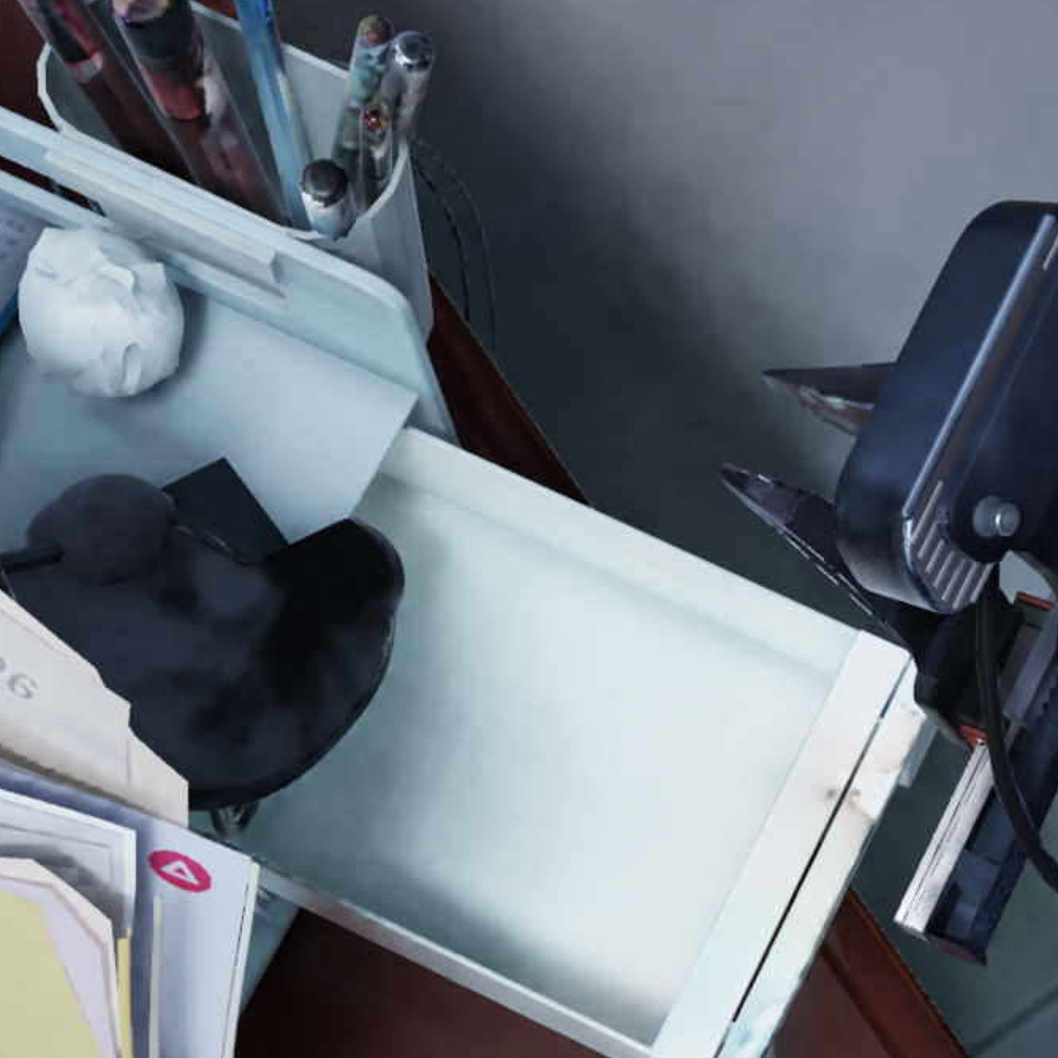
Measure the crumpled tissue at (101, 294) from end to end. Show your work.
Real span ≈ 3.9 cm
Edges: (101, 226), (101, 396)
Span in pixels = 396 − 226 = 170 px
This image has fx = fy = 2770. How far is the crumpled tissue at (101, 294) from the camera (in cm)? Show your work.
Depth = focal length × real span / span in pixels = 2770 × 3.9 / 170 = 63.5 cm
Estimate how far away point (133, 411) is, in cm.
66.6
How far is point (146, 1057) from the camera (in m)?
0.517
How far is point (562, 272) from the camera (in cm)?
165.7
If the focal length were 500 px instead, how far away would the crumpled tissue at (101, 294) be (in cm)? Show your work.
Depth = focal length × real span / span in pixels = 500 × 3.9 / 170 = 11.5 cm
